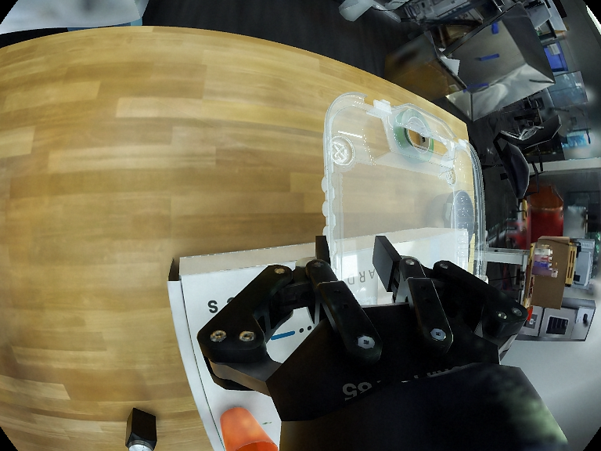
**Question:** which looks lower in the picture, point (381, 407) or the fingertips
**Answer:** Point (381, 407).

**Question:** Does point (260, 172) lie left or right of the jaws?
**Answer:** Left.

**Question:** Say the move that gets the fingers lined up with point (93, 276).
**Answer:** Left: 26.8cm and down: 5.4cm.

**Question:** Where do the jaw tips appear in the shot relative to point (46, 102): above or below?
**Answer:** Below.

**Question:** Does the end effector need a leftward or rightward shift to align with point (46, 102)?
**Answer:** Left.

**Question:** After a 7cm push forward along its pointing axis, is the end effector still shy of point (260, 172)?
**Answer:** Yes.

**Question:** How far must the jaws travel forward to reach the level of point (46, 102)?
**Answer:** 5.2cm.

